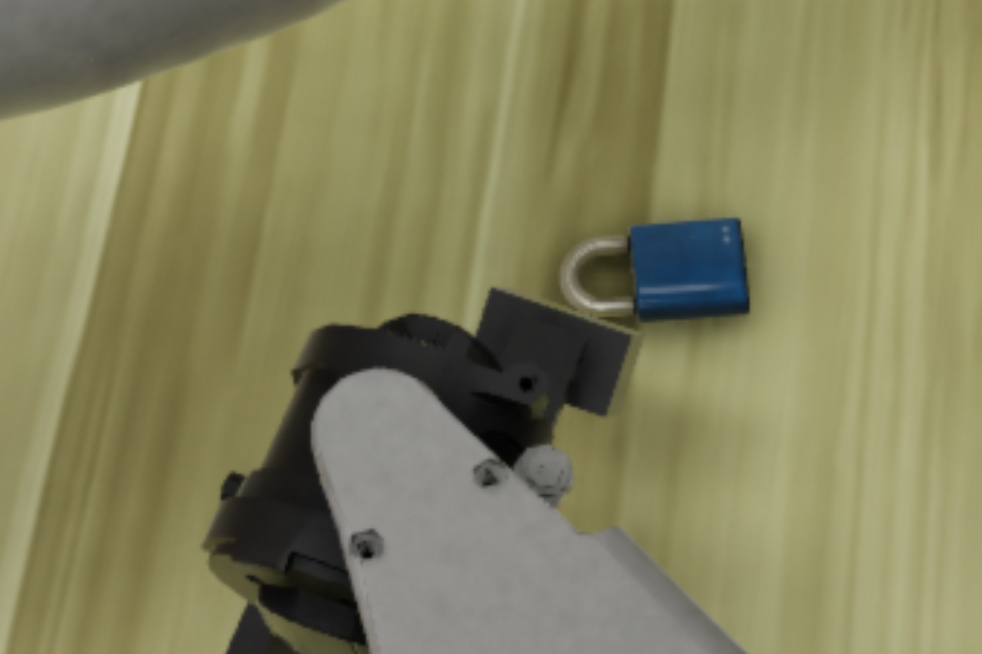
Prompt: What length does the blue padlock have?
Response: 60 millimeters, roughly.

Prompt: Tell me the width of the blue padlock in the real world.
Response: 34 millimeters or so.

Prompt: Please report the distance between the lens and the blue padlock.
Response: Its depth is about 857 millimeters.

